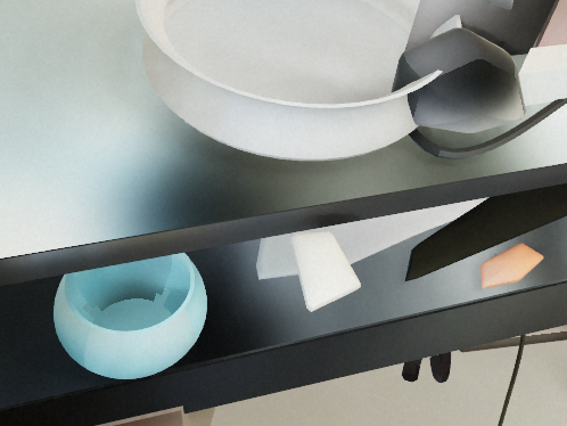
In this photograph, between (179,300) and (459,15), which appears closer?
(459,15)

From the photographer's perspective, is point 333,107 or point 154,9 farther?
point 154,9

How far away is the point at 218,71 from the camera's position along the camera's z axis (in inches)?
22.16

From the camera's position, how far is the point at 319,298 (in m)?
0.430

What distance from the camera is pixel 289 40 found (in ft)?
1.950

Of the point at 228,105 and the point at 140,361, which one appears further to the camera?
the point at 140,361

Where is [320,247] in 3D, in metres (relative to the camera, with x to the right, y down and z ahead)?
(0.020, 0.019, 0.449)

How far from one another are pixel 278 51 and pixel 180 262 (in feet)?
0.622

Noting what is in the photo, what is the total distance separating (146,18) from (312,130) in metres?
0.122

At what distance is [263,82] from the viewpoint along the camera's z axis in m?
0.560

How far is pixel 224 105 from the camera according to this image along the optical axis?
486 millimetres

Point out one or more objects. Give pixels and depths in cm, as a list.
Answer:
- white bowl [300,7]: 61.8 cm
- small white block [330,278]: 43.6 cm

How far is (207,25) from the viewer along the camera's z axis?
0.591 metres

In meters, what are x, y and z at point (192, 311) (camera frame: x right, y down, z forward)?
(-0.065, 0.071, 0.609)

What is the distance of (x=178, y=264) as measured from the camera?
2.189 feet

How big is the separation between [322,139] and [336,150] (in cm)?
1.2

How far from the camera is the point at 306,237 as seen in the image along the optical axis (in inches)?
17.92

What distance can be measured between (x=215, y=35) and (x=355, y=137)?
0.513ft
